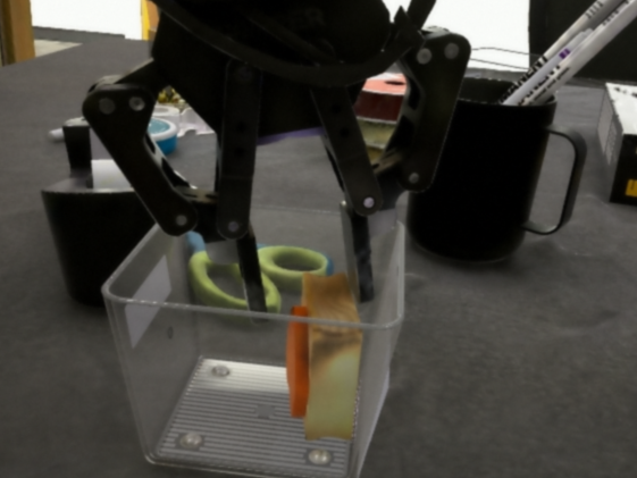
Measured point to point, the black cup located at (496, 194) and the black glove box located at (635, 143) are 20.8 cm apart.
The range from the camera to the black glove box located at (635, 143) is 59.1 cm.
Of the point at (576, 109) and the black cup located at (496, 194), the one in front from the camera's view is the black cup located at (496, 194).
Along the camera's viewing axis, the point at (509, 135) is 43.4 cm out.
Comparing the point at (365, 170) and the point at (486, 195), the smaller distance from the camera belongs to the point at (365, 170).
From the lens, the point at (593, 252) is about 51.1 cm away.
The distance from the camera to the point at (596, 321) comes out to 41.1 cm.
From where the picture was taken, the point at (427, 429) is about 31.4 cm away.
